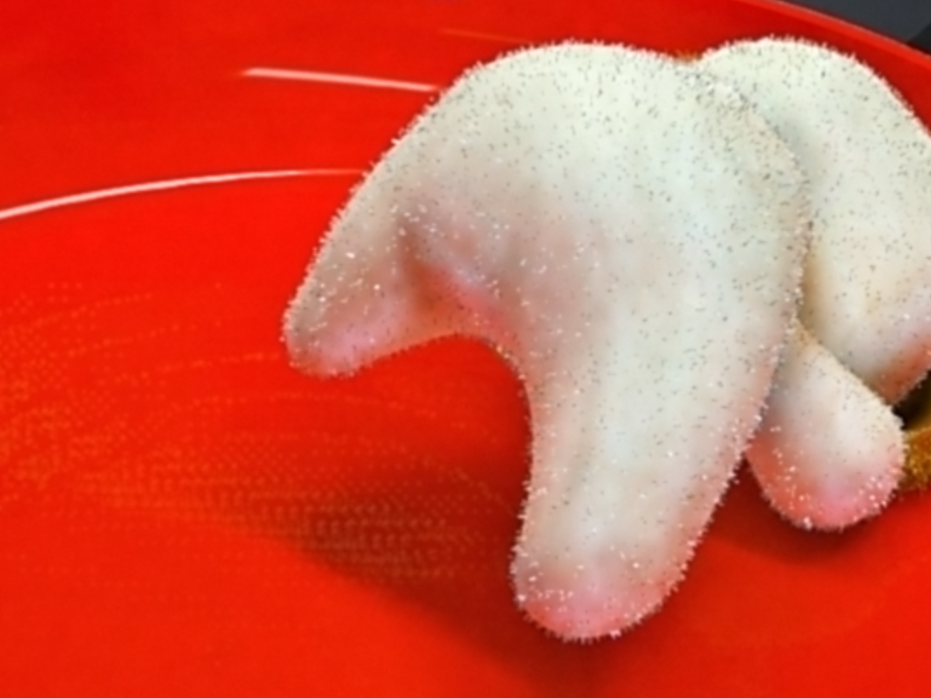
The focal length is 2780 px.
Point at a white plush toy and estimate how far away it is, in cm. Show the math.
Pixel: (836, 351)
Edges: (455, 80), (861, 517)
Size in the image = sqrt((861 - 455)**2 + (517 - 80)**2) = 596 px
Actual size ~ 5.1 cm
Depth = focal length * actual size / size in the image = 2780 * 5.1 / 596 = 23.8 cm
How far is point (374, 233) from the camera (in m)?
0.23
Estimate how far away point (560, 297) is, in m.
0.22
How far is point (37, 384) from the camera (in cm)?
26.7
